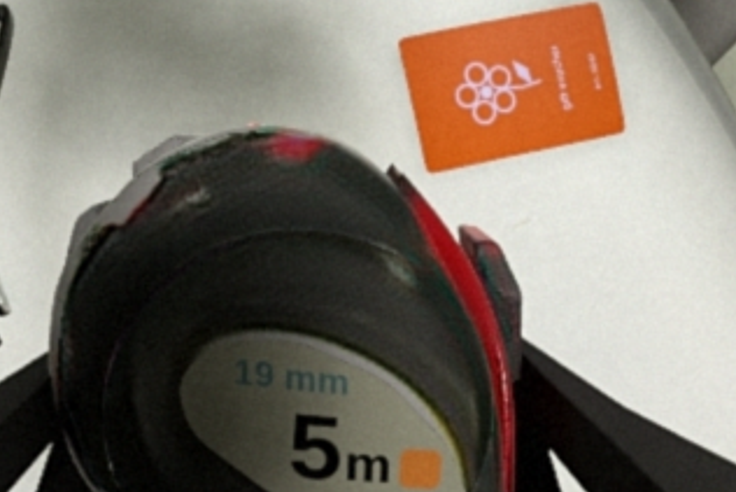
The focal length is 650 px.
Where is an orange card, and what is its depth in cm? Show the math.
Pixel: (527, 108)
Endpoints: (498, 18), (527, 153)
Size in pixels = √((527 - 498)² + (153 - 18)²) = 138 px
Real size ≈ 5.5 cm
Distance from the camera = focal length · real size / size in pixels = 650 · 5.5 / 138 = 25.9 cm
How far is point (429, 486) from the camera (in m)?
0.08
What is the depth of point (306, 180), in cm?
8.2
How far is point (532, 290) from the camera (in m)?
0.26
